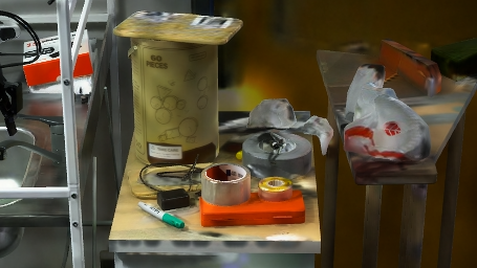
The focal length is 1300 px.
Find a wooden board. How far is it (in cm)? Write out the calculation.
Location: (169, 31)
Opposite edges: (121, 23), (235, 32)
Size in pixels = √((235 − 121)² + (32 − 23)²) = 114 px
True size ≈ 24.3 cm
Distance from the camera = focal length × true size / size in pixels = 1300 × 24.3 / 114 = 277.1 cm
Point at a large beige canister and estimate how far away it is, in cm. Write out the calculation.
Location: (172, 104)
Opposite edges: (172, 41), (174, 163)
Size in pixels = √((174 − 172)² + (163 − 41)²) = 122 px
True size ≈ 26.2 cm
Distance from the camera = focal length × true size / size in pixels = 1300 × 26.2 / 122 = 279.2 cm
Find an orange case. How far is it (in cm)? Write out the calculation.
Location: (257, 208)
Opposite edges: (200, 210), (305, 206)
Size in pixels = √((305 − 200)² + (210 − 206)²) = 105 px
True size ≈ 20.0 cm
Distance from the camera = focal length × true size / size in pixels = 1300 × 20.0 / 105 = 247.6 cm
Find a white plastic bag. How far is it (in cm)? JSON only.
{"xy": [369, 134], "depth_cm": 285.5}
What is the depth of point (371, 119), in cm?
286.1
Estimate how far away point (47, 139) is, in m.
2.89
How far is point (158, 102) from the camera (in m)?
2.65
